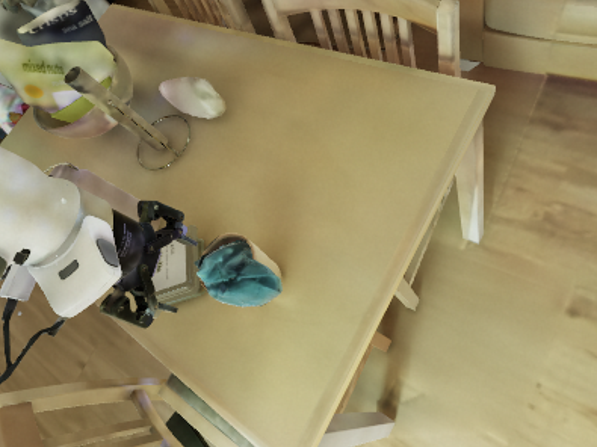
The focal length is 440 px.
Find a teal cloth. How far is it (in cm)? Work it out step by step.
Pixel: (238, 280)
Endpoints: (211, 251), (262, 304)
Size in pixels = √((262 - 211)² + (304 - 251)²) = 74 px
Actual size ≈ 11.7 cm
Depth = focal length × actual size / size in pixels = 440 × 11.7 / 74 = 69.6 cm
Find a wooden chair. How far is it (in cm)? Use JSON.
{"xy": [289, 3], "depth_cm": 104.0}
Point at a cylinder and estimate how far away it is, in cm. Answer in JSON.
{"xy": [100, 100], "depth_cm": 91.5}
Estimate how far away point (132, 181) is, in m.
1.084
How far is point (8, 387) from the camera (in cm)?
188.4
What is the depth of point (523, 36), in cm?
142.5
